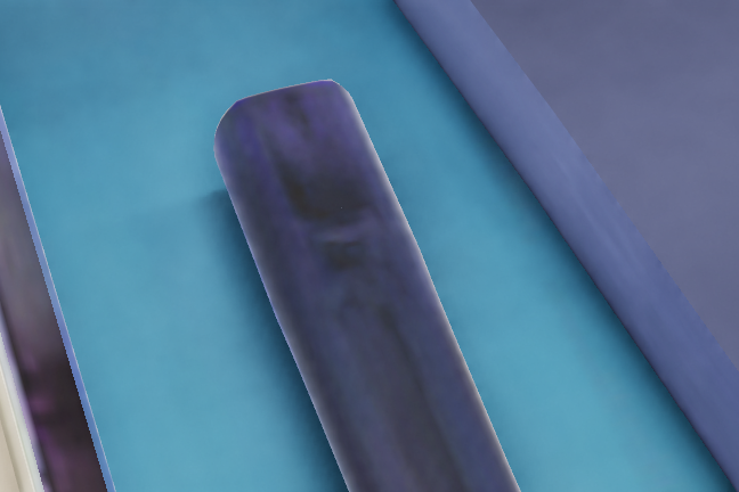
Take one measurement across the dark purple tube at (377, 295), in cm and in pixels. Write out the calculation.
Actual span ≈ 3.2 cm
Edge pixels: (284, 335), (429, 274)
Span in the image = sqrt((429 - 284)^2 + (335 - 274)^2) = 157 px
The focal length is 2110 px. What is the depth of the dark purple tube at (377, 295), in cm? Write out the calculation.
Distance from the camera = focal length * actual span / span in the image = 2110 * 3.2 / 157 = 43.0 cm
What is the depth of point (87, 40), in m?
0.501
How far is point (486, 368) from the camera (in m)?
0.451
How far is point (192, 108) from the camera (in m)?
0.490
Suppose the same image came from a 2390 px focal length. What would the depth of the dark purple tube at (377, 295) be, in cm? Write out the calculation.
Distance from the camera = focal length * actual span / span in the image = 2390 * 3.2 / 157 = 48.7 cm
